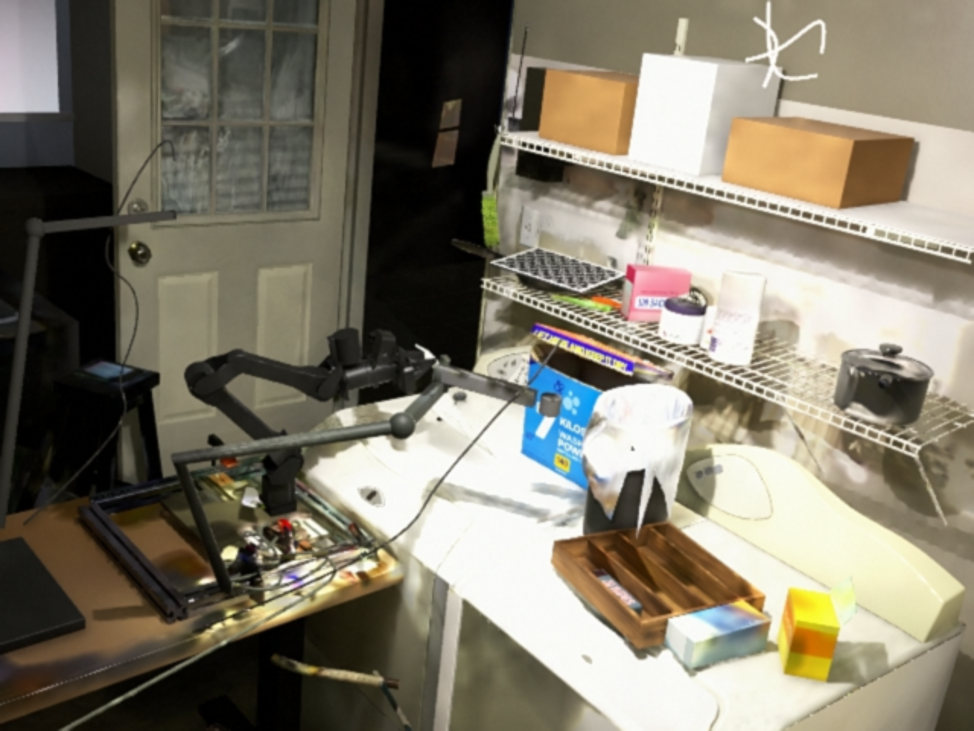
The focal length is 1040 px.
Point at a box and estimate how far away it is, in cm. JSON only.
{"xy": [810, 166], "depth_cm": 208.4}
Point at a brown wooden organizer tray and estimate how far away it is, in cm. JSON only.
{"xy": [662, 565], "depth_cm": 202.7}
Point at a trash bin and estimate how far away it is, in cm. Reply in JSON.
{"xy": [635, 466], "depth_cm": 200.6}
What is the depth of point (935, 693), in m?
1.981
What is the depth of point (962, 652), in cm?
232.3
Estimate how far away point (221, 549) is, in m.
2.109
